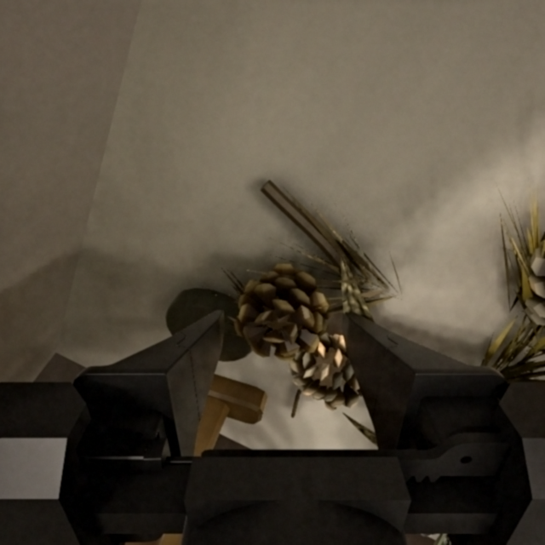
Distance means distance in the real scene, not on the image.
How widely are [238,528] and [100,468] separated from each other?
0.181 feet

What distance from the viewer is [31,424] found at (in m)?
0.092

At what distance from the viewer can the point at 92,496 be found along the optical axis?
0.332 ft

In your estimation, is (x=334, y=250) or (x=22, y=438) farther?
(x=334, y=250)

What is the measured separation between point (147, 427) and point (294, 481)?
51 mm

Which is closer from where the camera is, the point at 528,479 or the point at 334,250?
the point at 528,479

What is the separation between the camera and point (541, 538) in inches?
3.67

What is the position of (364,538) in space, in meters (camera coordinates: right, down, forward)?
(0.018, 0.054, 0.075)

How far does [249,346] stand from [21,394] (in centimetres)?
15.3

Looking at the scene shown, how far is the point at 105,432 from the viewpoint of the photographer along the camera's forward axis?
11.0 centimetres

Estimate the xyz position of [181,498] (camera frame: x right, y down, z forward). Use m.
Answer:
(-0.025, 0.062, 0.102)

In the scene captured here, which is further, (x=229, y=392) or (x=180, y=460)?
(x=229, y=392)

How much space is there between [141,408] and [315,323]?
88mm

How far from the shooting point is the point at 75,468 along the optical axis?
0.093 meters

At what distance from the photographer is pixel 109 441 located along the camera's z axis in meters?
0.112

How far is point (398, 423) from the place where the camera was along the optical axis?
0.122 meters

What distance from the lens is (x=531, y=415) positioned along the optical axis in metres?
0.095

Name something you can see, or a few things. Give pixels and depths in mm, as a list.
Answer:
- brown pinecone (299,310): 169 mm
